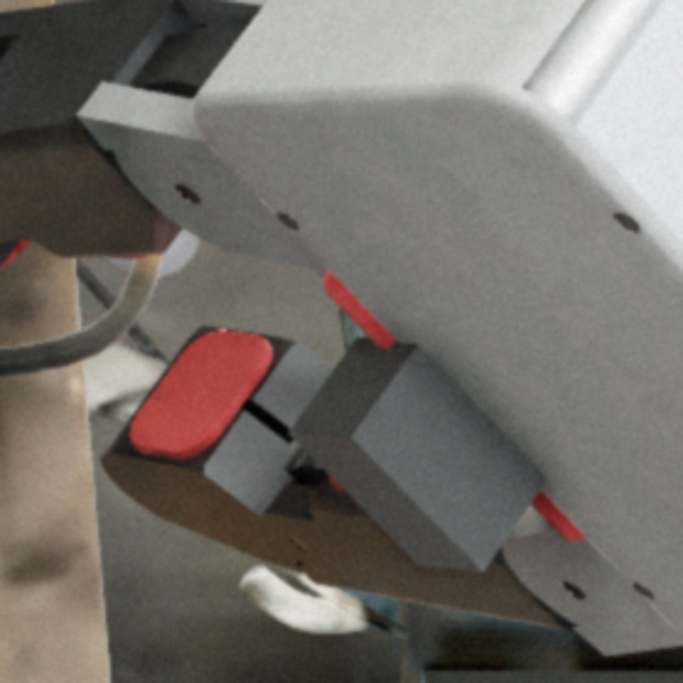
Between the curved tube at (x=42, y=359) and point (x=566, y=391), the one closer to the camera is point (x=566, y=391).
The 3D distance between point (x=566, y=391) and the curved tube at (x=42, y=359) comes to 172 millimetres.
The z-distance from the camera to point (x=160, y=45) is 950 millimetres.
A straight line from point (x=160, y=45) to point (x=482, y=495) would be 109 millimetres long.
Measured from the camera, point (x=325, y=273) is 925 millimetres away.
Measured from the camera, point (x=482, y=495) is 929 millimetres away.
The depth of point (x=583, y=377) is 886 millimetres.
